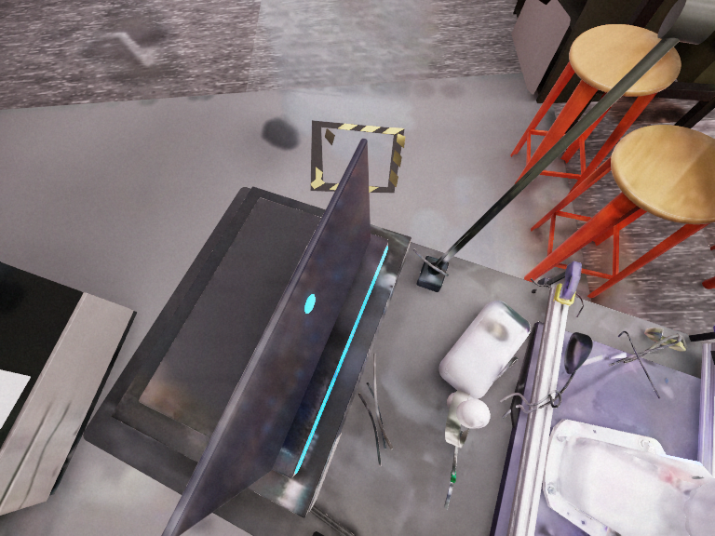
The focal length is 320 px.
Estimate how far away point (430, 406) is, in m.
0.587
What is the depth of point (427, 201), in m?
1.668
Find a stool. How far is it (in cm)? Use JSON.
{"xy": [650, 161], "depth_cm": 91.7}
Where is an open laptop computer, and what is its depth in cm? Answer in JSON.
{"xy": [274, 350], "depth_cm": 29.2}
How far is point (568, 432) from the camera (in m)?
0.531
